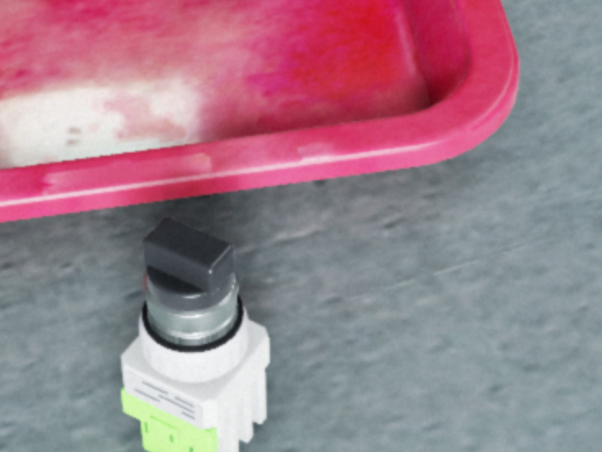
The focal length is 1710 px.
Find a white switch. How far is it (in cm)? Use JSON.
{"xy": [190, 279], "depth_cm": 42.3}
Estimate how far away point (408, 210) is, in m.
0.518
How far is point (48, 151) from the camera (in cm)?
54.7
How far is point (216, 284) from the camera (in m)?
0.421
